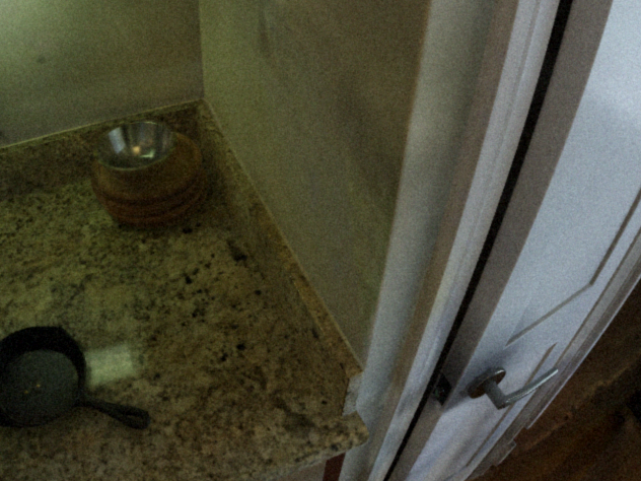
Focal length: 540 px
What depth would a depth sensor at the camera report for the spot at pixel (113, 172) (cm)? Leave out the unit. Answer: 79.7
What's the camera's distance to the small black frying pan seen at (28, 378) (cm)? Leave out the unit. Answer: 65.3
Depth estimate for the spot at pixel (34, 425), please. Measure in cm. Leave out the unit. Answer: 57.9
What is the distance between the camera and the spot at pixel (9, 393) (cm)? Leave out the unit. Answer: 63.2
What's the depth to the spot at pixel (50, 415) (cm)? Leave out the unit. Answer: 62.0
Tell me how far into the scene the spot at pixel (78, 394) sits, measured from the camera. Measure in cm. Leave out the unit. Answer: 61.7
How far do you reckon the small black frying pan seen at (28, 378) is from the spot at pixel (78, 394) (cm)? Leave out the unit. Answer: 10.1
